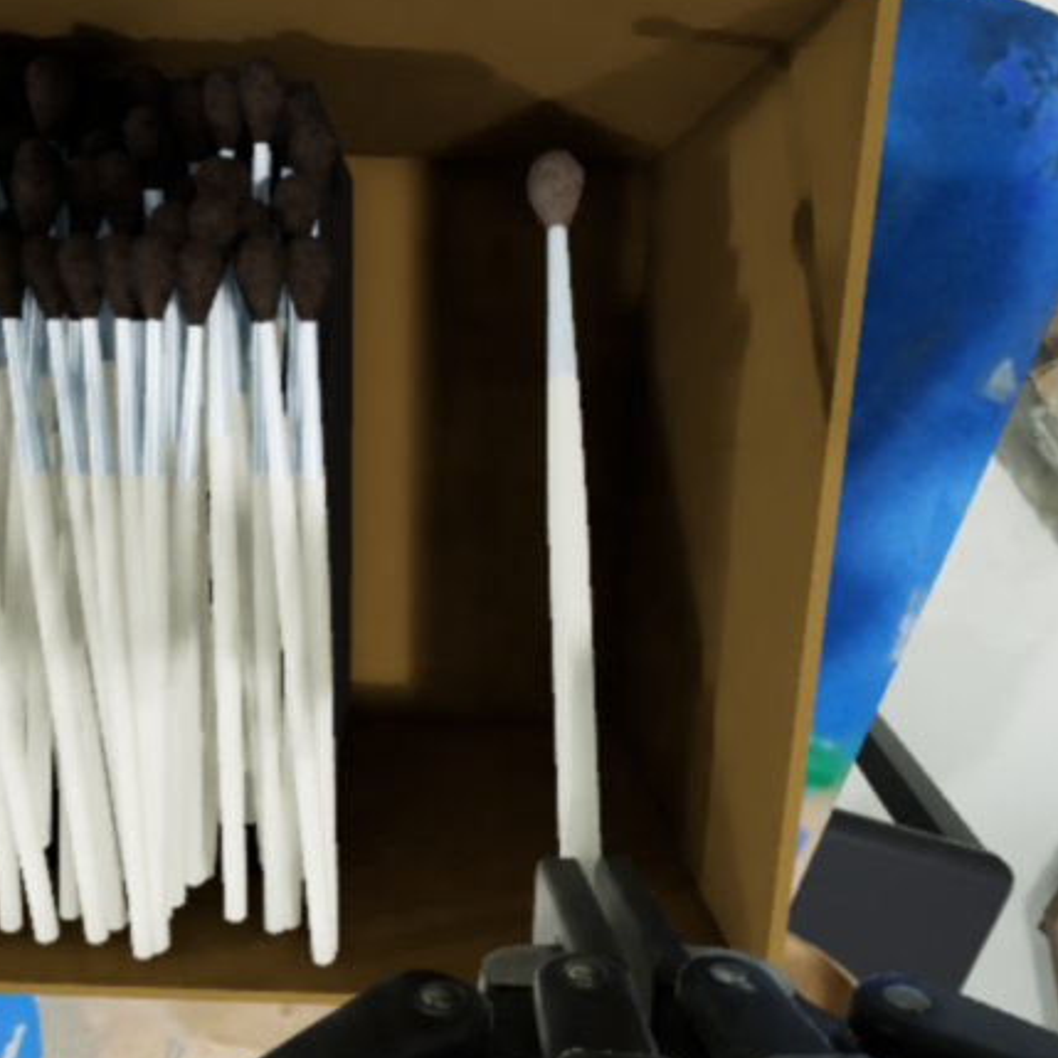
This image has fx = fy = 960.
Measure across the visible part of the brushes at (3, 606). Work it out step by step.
Physical span ≈ 24.4 cm
Edges: (3, 46), (3, 929)
Span in pixels = 929 - 46 = 883 px
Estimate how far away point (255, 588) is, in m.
0.261
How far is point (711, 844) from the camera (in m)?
0.306
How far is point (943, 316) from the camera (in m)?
0.416
